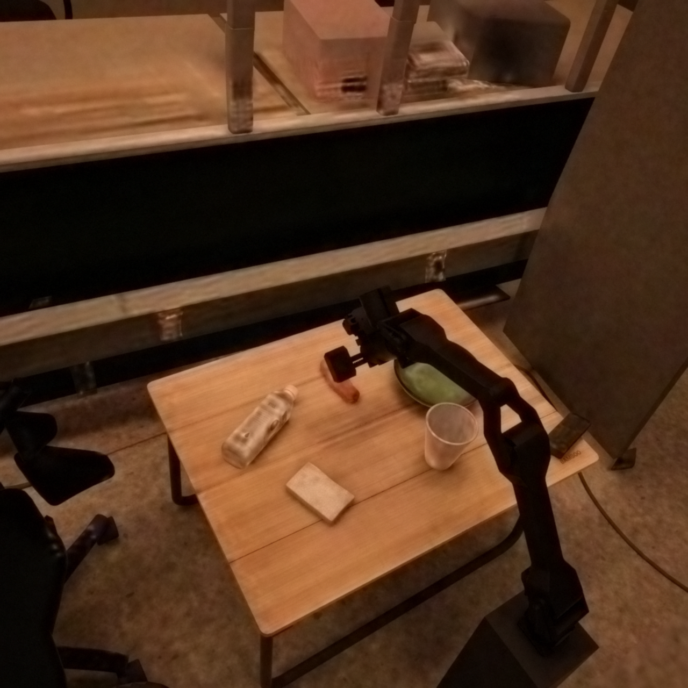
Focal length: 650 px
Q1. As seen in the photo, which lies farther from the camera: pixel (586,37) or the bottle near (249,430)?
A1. pixel (586,37)

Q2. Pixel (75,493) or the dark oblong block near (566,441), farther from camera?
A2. the dark oblong block near (566,441)

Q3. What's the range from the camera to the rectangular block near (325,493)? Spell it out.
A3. four feet

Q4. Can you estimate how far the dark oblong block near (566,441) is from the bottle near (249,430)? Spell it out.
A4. two feet

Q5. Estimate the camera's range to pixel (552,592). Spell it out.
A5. three feet

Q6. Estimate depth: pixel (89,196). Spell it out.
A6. five feet

